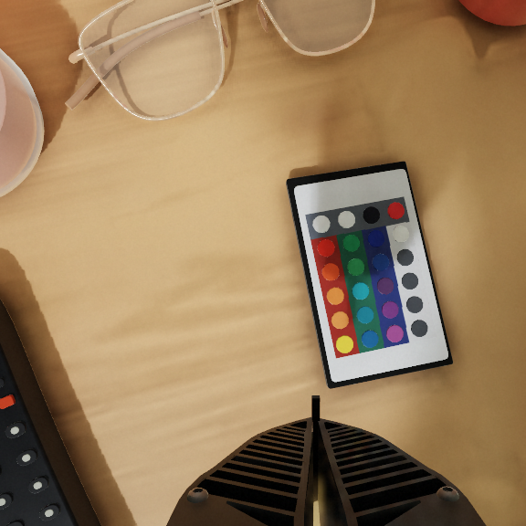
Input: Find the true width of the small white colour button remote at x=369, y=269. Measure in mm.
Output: roughly 56 mm
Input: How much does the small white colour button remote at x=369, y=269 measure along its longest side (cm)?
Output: I'd guess 9.2 cm.
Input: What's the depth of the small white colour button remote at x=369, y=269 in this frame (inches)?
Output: About 7.7 in from the camera.
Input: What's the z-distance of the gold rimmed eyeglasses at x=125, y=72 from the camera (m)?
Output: 0.185 m from the camera.
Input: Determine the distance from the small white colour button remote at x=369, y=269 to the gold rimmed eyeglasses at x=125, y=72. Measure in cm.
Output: About 13.1 cm apart.
